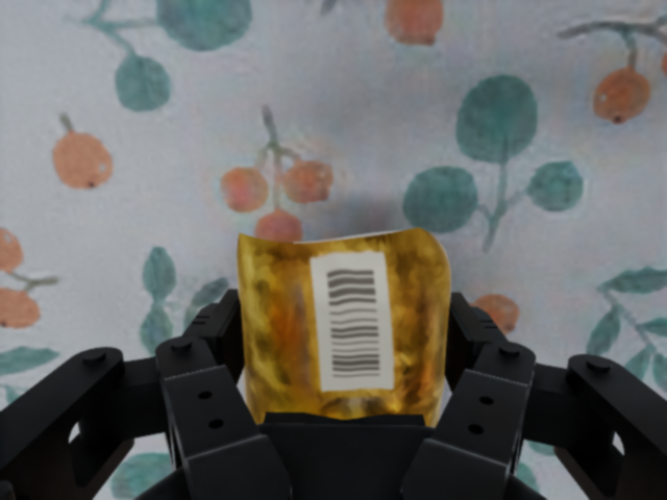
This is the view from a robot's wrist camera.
how far away is the surface at (352, 400) from the camera in this shot
In metres, please. No need to be exact.
Answer: approximately 0.14 m
In this picture, how far from the camera is the surface at (309, 465), in metres? No need to be exact.
Answer: approximately 0.08 m
How far off is the surface at (437, 479) from whoever took this picture, in metres? No need to be exact.
Answer: approximately 0.06 m
